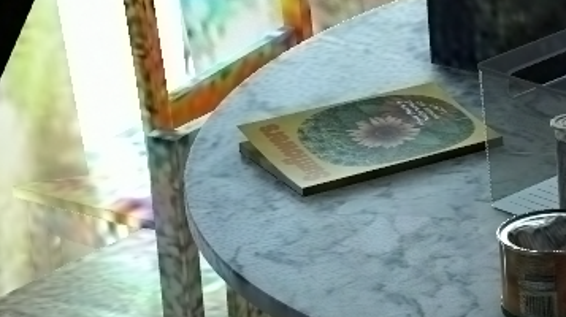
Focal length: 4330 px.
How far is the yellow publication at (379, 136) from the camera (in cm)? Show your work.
Real span ≈ 19.6 cm
Edges: (256, 164), (473, 115)
Span in the image = sqrt((473 - 256)^2 + (164 - 115)^2) = 222 px
Depth = focal length * real span / span in the image = 4330 * 19.6 / 222 = 382.3 cm
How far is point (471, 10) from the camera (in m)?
3.84
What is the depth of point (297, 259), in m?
3.49
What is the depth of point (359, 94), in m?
3.83
